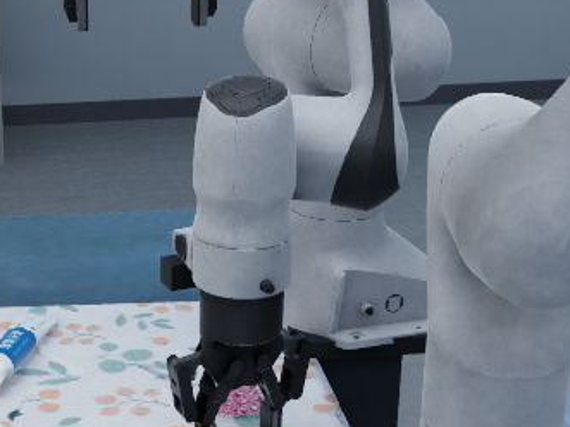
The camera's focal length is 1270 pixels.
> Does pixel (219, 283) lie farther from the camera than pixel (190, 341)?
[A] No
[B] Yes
A
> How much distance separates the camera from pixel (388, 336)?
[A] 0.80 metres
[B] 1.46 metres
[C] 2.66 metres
B
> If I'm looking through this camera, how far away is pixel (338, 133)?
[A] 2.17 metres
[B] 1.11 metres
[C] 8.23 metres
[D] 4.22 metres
B
